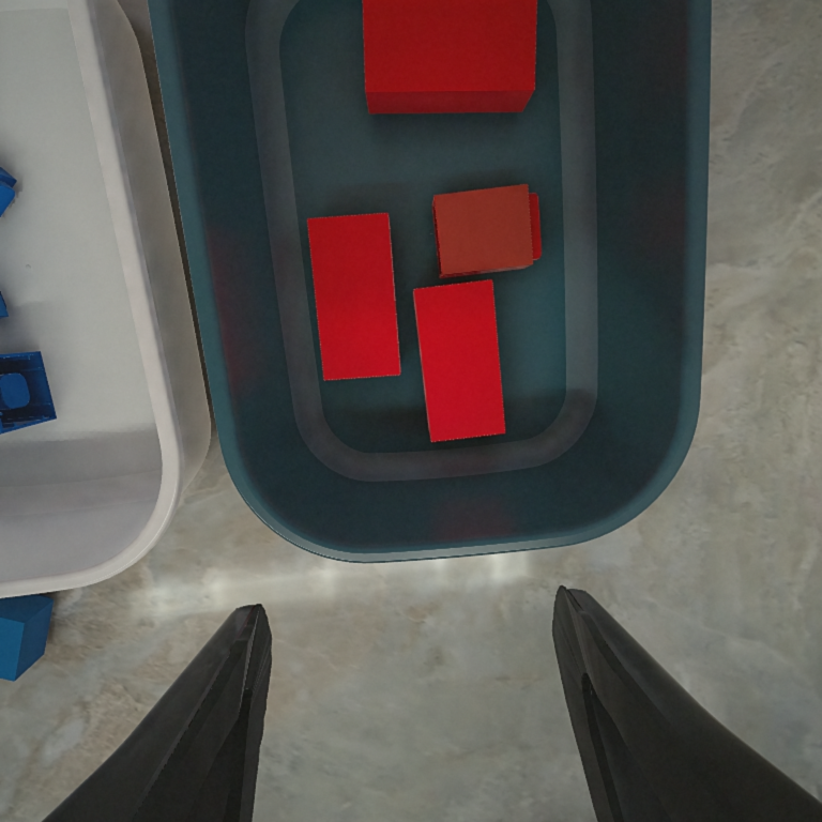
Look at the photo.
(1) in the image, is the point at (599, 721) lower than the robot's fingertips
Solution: Yes.
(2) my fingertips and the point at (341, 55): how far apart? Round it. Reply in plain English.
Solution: Straight-line range from the fingertips to the point at (341, 55): 9 in.
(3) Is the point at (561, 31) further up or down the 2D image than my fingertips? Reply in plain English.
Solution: The point at (561, 31) is further up in the 2D image.
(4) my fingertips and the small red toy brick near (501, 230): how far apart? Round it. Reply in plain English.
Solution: Straight-line range from the fingertips to the small red toy brick near (501, 230): 6 in.
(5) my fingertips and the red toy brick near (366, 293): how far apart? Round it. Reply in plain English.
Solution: Straight-line range from the fingertips to the red toy brick near (366, 293): 5 in.
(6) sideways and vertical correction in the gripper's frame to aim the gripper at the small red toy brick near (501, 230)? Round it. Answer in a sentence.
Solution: The in-plane displacement from the gripper axis to the small red toy brick near (501, 230) amounts to 2 in to the right and 2 in up.
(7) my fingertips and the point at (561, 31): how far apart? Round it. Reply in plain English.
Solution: Straight-line range from the fingertips to the point at (561, 31): 9 in.
